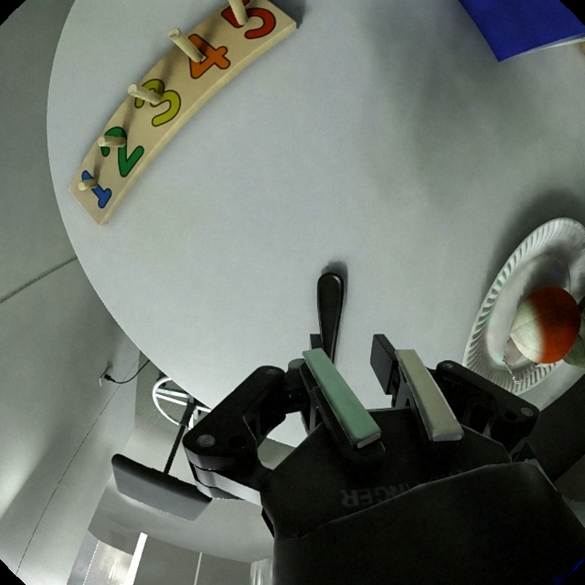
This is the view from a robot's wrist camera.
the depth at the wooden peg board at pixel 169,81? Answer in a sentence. The wooden peg board at pixel 169,81 lies at roughly 133 millimeters from the camera.
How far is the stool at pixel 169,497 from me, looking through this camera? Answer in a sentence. The distance between the lens and the stool at pixel 169,497 is 844 millimeters.
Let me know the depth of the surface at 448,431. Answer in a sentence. In this image, the depth of the surface at 448,431 is roughly 66 millimeters.
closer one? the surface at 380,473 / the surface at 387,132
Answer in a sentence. Of the surface at 380,473 and the surface at 387,132, the camera is closer to the surface at 380,473.
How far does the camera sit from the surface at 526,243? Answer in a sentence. From the lens, the surface at 526,243 is about 169 millimeters away.
